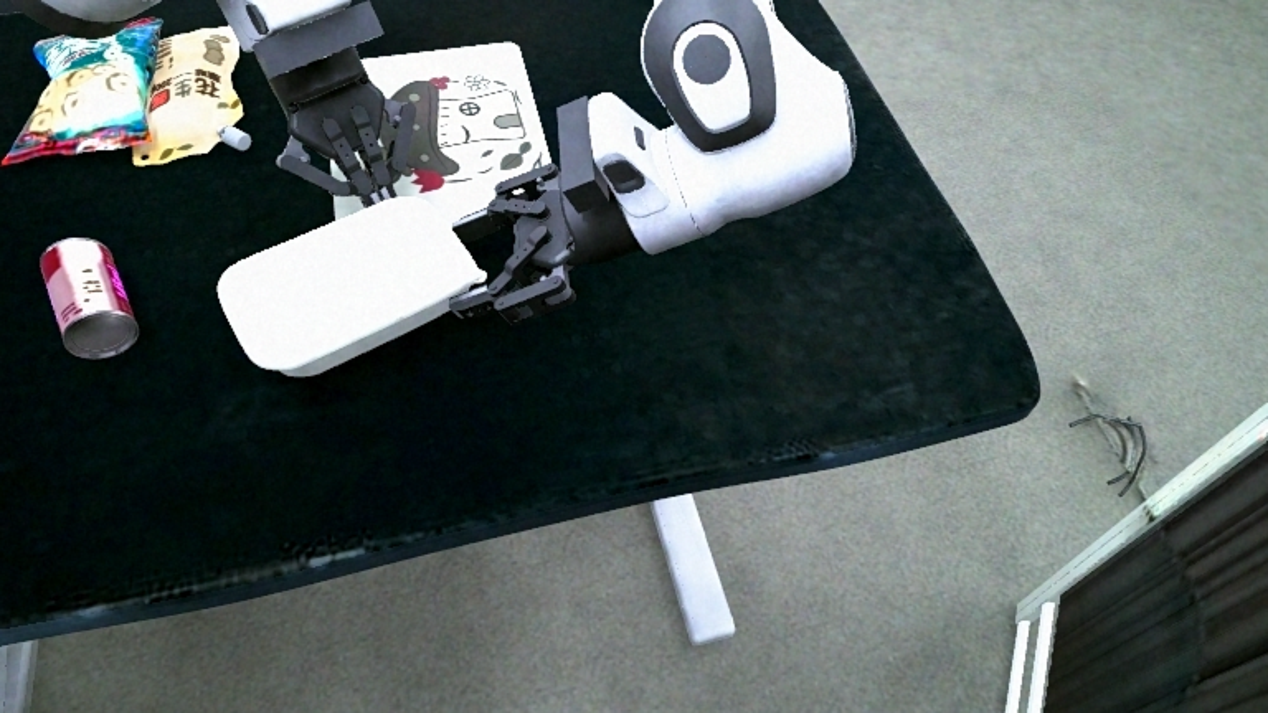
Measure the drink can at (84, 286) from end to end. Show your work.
Physical size ≈ 10.0 cm
Edge pixels: (69, 239), (108, 357)
Size in the image = sqrt((108 - 69)^2 + (357 - 239)^2) = 124 px
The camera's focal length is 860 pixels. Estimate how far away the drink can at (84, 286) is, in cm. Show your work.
Depth = focal length * physical size / size in the image = 860 * 10.0 / 124 = 69.4 cm
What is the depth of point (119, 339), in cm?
68.2
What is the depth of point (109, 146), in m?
0.798
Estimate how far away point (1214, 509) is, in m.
0.902
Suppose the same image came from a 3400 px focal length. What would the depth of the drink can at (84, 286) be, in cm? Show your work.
Depth = focal length * physical size / size in the image = 3400 * 10.0 / 124 = 274.2 cm
